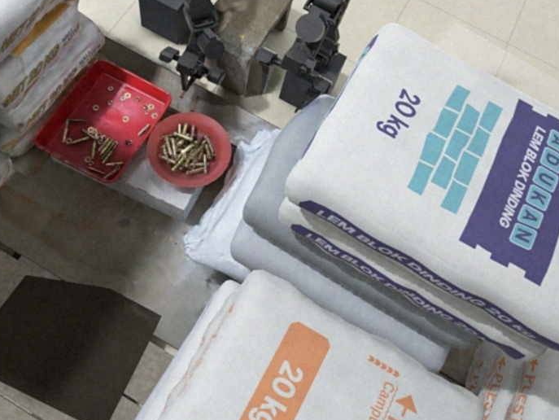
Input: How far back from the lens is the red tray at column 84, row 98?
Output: Approximately 152.9 cm.
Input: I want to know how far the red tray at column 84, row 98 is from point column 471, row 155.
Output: Approximately 108.1 cm.
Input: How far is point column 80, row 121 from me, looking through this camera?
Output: Approximately 149.8 cm.
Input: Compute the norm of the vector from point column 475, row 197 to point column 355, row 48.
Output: Approximately 123.0 cm.
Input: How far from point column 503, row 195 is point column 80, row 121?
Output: Approximately 110.2 cm.
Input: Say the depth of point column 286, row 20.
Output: Approximately 188.1 cm.
